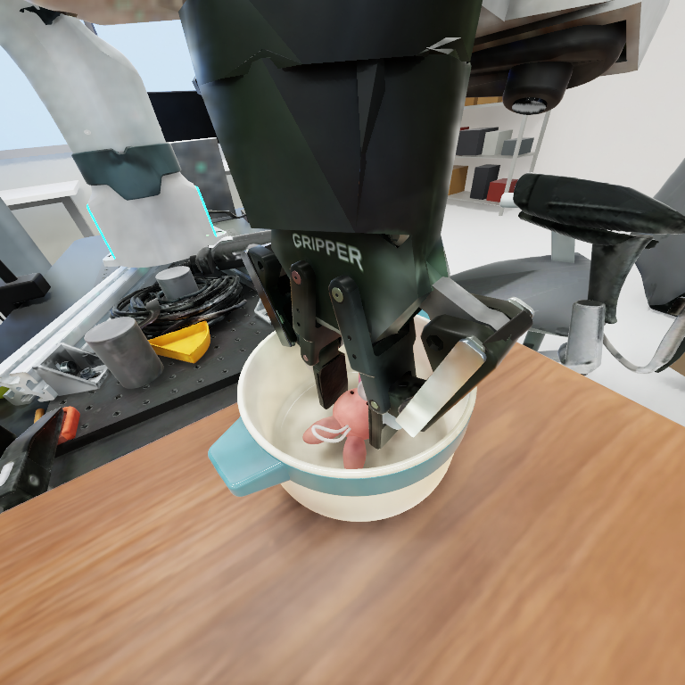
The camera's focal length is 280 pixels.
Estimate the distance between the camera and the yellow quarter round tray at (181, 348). 0.331 m
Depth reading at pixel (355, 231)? 0.074 m
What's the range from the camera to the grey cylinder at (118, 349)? 0.264 m
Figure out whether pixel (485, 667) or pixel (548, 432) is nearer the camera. Pixel (485, 667)
